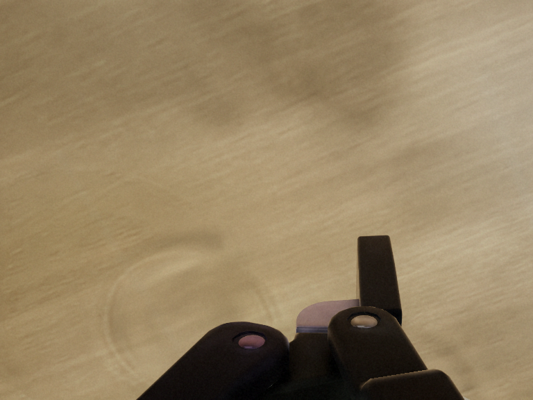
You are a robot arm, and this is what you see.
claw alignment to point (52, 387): left by 140 mm and down by 94 mm
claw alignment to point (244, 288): left by 64 mm and down by 53 mm
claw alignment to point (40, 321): left by 141 mm and down by 66 mm
